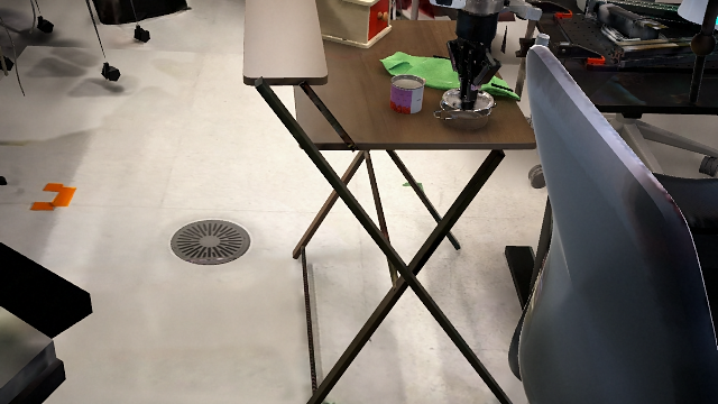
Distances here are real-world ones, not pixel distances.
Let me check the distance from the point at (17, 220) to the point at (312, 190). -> 0.90m.
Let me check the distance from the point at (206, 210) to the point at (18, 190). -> 0.60m.
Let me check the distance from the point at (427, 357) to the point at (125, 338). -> 0.75m.
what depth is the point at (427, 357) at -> 2.09m.
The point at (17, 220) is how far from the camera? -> 2.48m.
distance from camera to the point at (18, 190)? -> 2.62m.
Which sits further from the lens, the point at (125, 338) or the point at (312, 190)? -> The point at (312, 190).
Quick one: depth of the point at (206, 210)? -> 2.59m.
